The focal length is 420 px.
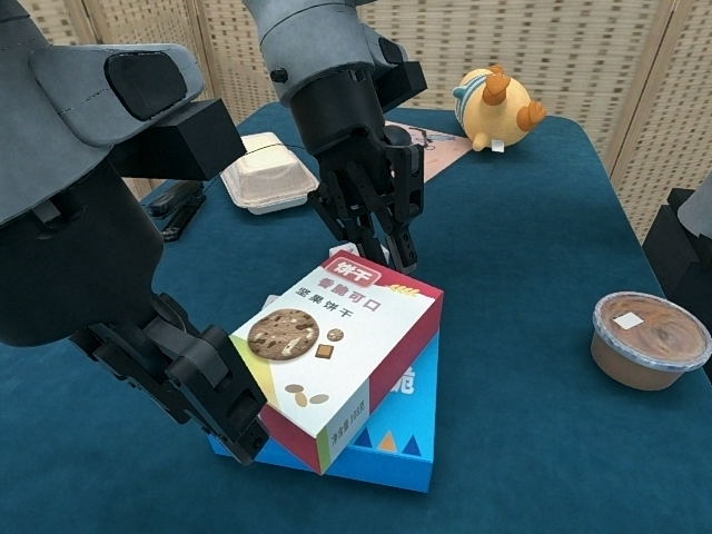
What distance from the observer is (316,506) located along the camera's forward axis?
0.983 feet

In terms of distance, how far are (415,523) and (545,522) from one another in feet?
0.290

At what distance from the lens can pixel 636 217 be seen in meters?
1.426

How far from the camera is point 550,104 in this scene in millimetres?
1236

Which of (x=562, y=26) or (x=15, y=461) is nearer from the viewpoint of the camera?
(x=15, y=461)

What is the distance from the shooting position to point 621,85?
117.4cm

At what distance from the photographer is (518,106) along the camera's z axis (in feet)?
2.275

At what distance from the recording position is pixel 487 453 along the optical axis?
0.327m

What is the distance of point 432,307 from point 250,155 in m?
0.420

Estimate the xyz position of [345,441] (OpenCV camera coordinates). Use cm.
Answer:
(-0.7, 11.6, 28.2)

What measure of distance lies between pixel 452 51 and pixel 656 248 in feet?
2.771

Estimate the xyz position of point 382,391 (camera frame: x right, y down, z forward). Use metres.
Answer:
(0.019, 0.089, 0.305)

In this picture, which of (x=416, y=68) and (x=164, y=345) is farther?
(x=416, y=68)

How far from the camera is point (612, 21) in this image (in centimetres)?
109.0

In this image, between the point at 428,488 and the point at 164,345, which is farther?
the point at 428,488

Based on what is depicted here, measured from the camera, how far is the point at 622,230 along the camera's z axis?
560 millimetres

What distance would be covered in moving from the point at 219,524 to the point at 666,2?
1.406 metres
